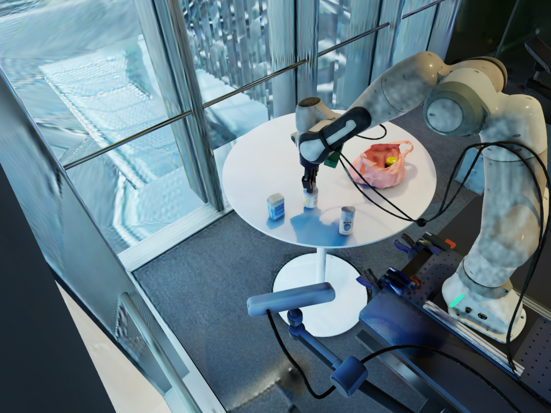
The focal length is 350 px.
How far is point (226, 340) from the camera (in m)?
2.10
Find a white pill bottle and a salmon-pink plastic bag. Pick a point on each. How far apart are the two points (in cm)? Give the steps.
White pill bottle: at (311, 201), depth ≈ 130.9 cm
Salmon-pink plastic bag: at (391, 175), depth ≈ 133.4 cm
Offset in the image plane ≈ 32.1 cm
Depth offset = 133.4 - 130.9 = 2.5 cm
Distance = sqrt(offset in the image plane^2 + depth offset^2) = sqrt(32.1^2 + 2.5^2) = 32.2 cm
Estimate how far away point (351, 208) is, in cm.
118.2
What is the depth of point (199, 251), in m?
2.57
